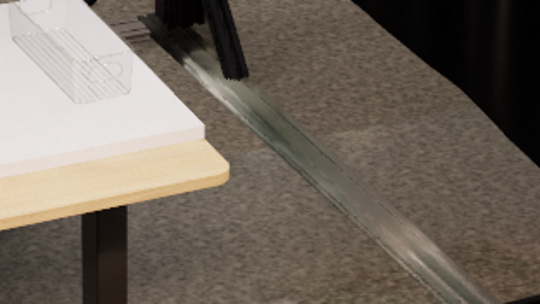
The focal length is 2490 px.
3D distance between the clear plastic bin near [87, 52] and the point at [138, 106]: 0.19 m
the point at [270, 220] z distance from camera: 4.46 m
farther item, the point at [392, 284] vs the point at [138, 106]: the point at [392, 284]
